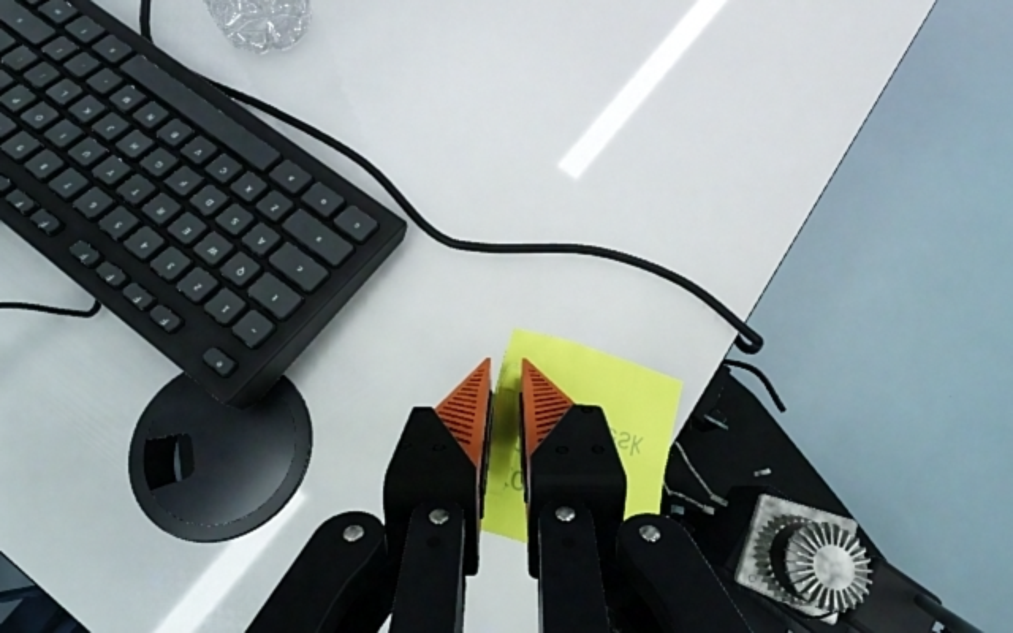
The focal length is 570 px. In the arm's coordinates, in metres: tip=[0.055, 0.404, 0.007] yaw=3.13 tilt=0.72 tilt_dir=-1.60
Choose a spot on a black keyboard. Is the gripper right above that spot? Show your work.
Black keyboard: at (168, 168)
Spot straight below the gripper: (504, 428)
Offset right in the image ≈ -0.182 m
Offset up in the image ≈ 0.134 m
Image right, in the arm's axes = (cos(yaw), sin(yaw)) = (cos(3.13), sin(3.13)) = (-1.000, 0.012)
Image up, in the arm's axes = (-sin(yaw), cos(yaw)) = (-0.012, -1.000)
Move = offset right × image right + offset up × image up = -0.182 × (-1.000, 0.012) + 0.134 × (-0.012, -1.000) = (0.180, -0.136) m
Target = tip + move = (0.055, 0.404) + (0.180, -0.136) = (0.235, 0.268) m
Length of the move = √(0.180² + (-0.136)²) = 0.226 m
Lined up (within 0.02 m)? 0.226 ≥ 0.02, so no
